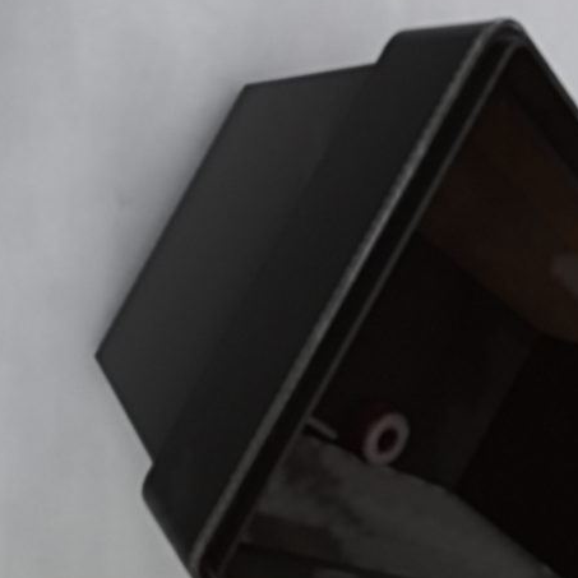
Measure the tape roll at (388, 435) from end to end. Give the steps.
Real size ≈ 3.9 cm
Edges: (359, 460), (394, 408)
Size in pixels = √((394 − 359)² + (460 − 408)²) = 63 px
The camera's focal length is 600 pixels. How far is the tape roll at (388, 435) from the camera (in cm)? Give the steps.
Depth = focal length × real size / size in pixels = 600 × 3.9 / 63 = 37.1 cm
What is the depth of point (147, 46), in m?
0.260
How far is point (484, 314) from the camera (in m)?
0.427
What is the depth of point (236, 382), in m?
0.172
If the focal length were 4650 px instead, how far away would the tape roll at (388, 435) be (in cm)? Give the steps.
Depth = focal length × real size / size in pixels = 4650 × 3.9 / 63 = 287.9 cm
